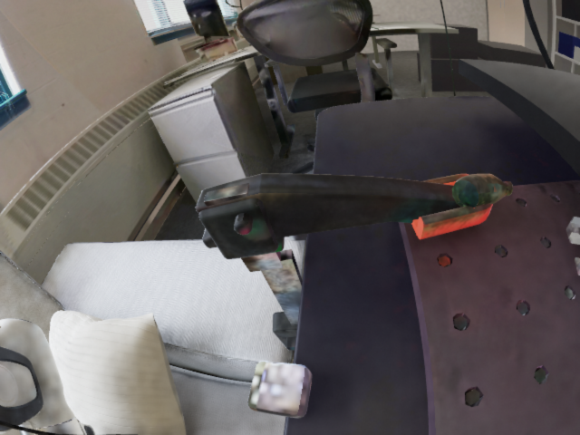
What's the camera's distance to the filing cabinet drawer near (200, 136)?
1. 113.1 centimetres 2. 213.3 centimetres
1
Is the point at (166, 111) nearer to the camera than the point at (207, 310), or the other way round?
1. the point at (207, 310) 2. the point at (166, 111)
1
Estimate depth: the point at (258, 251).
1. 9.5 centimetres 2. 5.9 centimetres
1
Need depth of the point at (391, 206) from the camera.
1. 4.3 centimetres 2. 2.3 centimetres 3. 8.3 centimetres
3
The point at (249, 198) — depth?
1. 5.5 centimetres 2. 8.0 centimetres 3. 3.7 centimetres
2
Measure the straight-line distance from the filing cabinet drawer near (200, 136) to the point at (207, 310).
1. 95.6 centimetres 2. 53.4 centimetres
1
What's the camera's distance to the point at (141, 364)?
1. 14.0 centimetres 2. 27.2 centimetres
2
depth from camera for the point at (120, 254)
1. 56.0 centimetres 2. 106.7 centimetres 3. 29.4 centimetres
1
